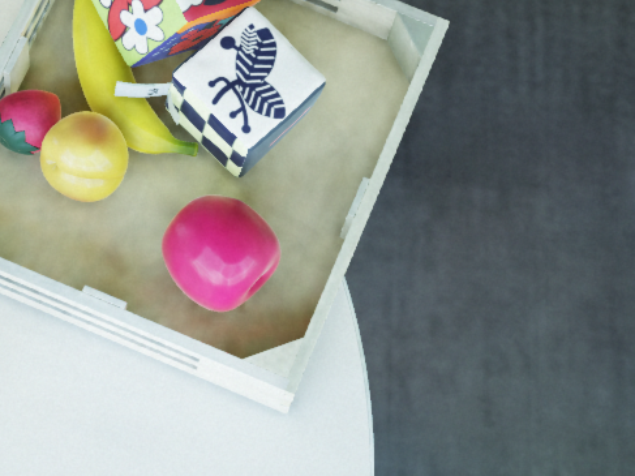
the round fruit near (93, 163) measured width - 0.06 m
